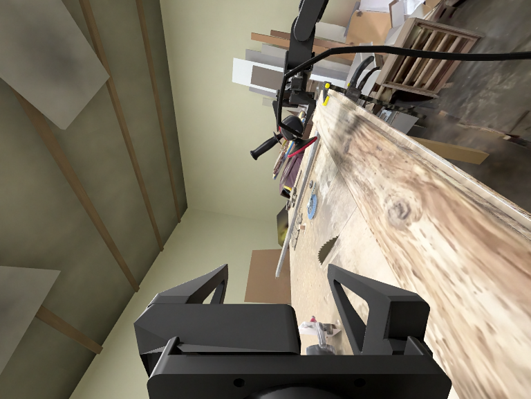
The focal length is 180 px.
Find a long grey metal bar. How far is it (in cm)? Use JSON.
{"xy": [290, 228], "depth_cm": 107.6}
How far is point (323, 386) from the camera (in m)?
0.06
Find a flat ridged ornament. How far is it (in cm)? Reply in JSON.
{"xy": [294, 235], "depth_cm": 101.3}
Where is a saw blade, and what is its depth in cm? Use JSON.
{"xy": [325, 249], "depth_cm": 54.5}
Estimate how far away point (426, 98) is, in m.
1.39
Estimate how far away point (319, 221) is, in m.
0.68
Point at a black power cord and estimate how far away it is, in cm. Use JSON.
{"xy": [431, 53], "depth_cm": 22.1}
